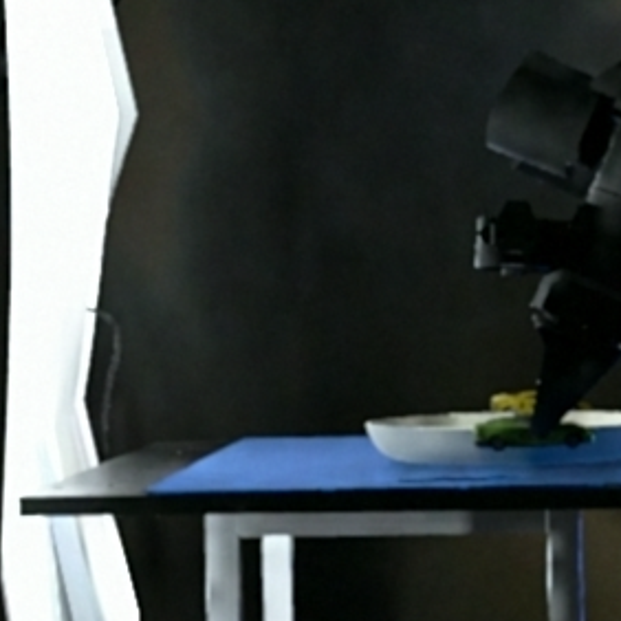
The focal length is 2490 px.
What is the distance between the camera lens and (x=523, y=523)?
1550 mm

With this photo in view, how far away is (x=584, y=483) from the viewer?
1.486 metres

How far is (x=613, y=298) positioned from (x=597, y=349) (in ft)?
0.171

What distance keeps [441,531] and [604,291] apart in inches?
7.92

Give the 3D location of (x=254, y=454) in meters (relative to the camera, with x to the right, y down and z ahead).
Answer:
(-0.041, 0.104, 1.803)

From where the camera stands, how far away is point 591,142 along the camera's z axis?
1.539 m

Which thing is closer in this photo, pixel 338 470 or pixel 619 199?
pixel 619 199

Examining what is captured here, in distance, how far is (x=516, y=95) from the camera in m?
1.546

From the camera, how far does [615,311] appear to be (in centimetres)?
145.2

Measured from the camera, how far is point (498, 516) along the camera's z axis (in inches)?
61.09

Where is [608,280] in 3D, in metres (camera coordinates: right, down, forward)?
(0.182, -0.018, 1.518)

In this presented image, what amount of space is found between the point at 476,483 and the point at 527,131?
0.729ft

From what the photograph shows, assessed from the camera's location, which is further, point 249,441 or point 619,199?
point 249,441

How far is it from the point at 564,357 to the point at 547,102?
0.159 meters

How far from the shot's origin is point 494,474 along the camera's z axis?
61.75 inches

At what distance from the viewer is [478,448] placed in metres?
1.543

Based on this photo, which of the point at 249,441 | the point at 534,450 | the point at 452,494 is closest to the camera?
the point at 452,494

